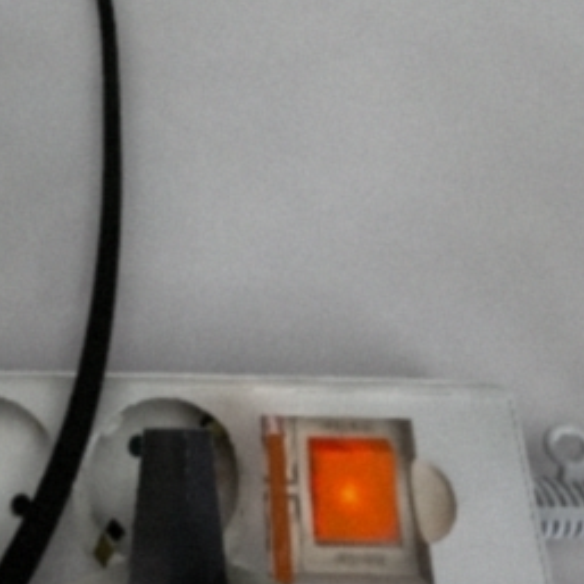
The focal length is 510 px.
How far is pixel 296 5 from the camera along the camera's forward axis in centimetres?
18.9

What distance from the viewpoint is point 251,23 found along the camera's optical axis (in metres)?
0.183

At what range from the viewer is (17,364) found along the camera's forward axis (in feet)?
0.500

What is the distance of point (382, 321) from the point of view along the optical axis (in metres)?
0.181

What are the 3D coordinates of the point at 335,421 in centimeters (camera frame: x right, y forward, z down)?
(0.7, 14.0, 2.7)

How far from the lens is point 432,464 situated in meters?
0.138

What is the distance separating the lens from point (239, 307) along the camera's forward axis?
17.1 cm

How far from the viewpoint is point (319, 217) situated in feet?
0.592

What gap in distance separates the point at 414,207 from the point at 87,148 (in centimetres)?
11.7

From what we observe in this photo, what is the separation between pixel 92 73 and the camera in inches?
6.55

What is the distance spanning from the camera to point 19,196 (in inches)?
6.15

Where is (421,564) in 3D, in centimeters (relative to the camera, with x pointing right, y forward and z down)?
(2.3, 13.9, 5.4)

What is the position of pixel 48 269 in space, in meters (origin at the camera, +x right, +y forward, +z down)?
(-0.082, 0.157, -0.009)
